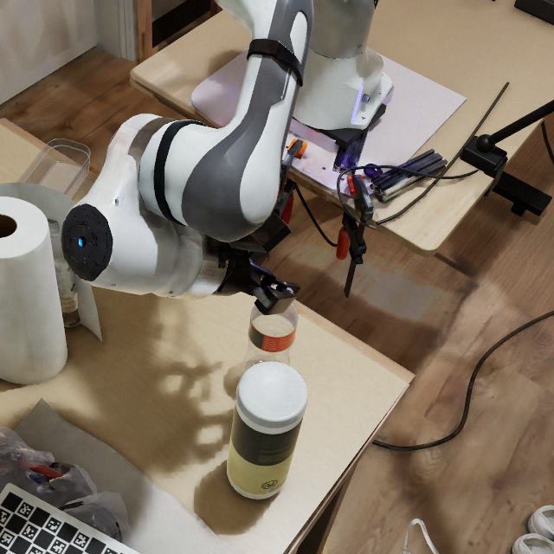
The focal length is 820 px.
Operator: Need depth of the paper sheet near (149, 511) from the camera.
Robot: 3.5 feet
Operator: How far away does the point at (437, 320) sit from the point where this was shot?
Robot: 7.5 feet
Operator: Checking: how far is the point at (490, 337) from my camera right now?
Robot: 7.5 feet
Operator: What's the camera depth reading for the point at (222, 398)?
Robot: 3.9 feet
Operator: please estimate depth for the point at (3, 18)
Robot: 8.1 feet
Operator: How distant is the point at (222, 398) from the paper sheet near (149, 511)?
Robot: 0.6 feet
Operator: The point at (52, 69) vs the point at (464, 193), which is nearer the lens?
Robot: the point at (464, 193)
